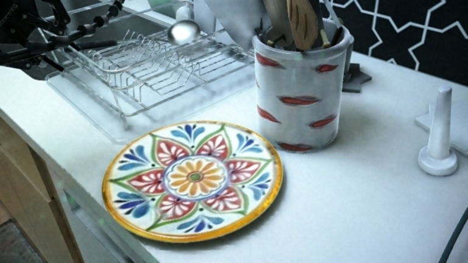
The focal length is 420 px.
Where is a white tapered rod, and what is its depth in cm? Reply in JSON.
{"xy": [437, 149], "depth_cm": 60.3}
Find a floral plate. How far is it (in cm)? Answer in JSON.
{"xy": [183, 179], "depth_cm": 62.6}
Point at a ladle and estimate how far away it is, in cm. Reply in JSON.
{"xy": [180, 32], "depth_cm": 94.4}
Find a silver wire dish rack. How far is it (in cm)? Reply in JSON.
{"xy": [159, 55], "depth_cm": 69.4}
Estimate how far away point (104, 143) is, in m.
0.715
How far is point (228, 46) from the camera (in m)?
0.799
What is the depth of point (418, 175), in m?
0.610
